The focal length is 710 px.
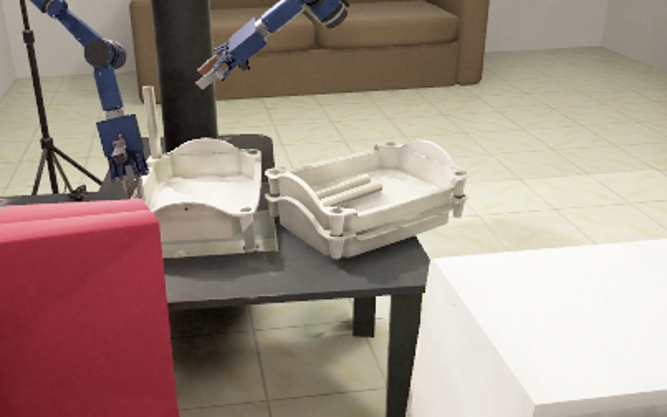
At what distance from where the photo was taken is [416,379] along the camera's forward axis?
4.326 ft

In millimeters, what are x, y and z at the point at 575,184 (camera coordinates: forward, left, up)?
(2951, -973, 97)

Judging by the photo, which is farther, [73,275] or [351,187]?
[351,187]

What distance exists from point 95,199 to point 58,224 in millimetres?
701

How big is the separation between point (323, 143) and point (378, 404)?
1862mm

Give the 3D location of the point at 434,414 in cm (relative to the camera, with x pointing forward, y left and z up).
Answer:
(123.0, -17.2, -35.3)

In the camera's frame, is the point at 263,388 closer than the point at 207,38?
Yes

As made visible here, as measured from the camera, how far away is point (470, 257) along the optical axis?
1229 millimetres

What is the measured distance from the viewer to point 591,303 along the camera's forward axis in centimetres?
110.5

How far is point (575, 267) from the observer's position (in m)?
1.207

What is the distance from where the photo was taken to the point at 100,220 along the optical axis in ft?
3.494

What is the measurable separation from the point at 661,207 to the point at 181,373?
1.923 meters

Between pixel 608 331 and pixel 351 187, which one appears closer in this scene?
pixel 608 331

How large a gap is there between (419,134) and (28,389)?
2646 millimetres

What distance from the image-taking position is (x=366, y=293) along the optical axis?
54.48 inches

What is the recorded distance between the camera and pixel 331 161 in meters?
1.713

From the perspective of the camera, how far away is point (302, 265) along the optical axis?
146.0 cm
